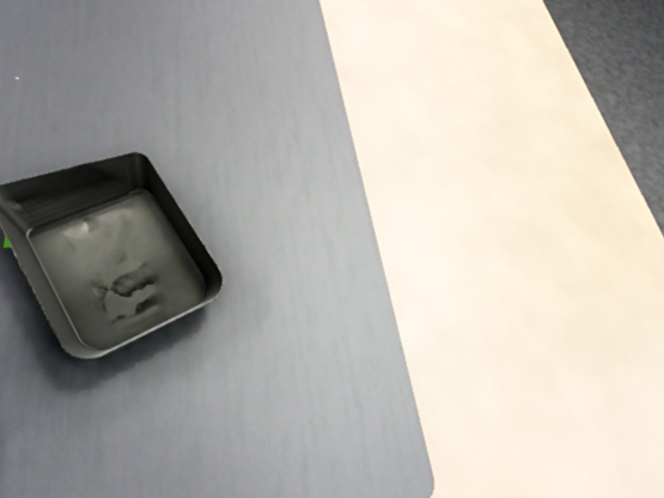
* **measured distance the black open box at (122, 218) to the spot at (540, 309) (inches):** 13.5
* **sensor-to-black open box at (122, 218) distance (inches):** 17.4
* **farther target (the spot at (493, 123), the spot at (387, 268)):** spot at (493, 123)
